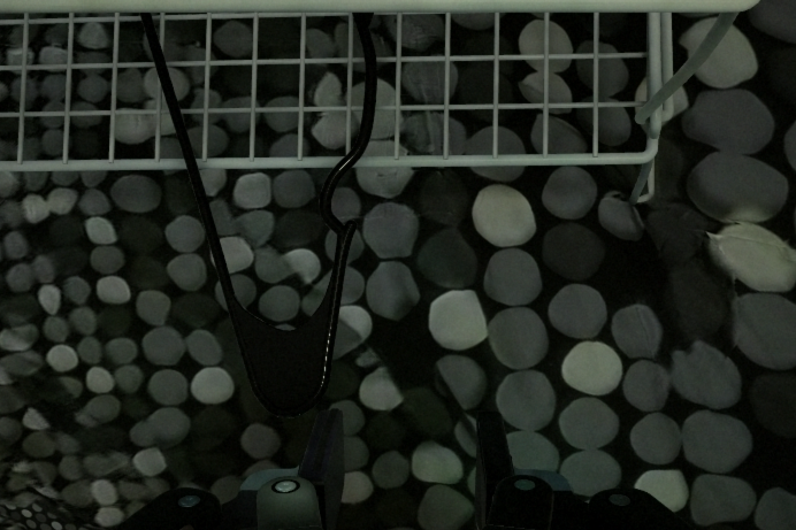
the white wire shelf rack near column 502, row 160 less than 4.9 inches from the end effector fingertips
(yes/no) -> No
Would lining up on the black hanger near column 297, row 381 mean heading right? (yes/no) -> No
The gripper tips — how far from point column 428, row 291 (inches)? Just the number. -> 14.8
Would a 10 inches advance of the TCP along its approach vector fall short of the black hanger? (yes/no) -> No
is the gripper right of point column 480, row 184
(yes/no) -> No
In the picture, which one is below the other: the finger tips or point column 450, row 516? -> Point column 450, row 516
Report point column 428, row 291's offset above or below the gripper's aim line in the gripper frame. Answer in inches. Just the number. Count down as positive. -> 2.6
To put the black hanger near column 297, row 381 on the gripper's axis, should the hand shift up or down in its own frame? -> down
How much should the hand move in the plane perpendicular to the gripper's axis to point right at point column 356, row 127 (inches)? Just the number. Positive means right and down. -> (-1.9, -1.7)
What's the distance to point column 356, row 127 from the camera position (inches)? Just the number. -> 23.5
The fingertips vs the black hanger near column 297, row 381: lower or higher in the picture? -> Lower
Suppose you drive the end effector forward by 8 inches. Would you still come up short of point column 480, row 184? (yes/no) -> Yes
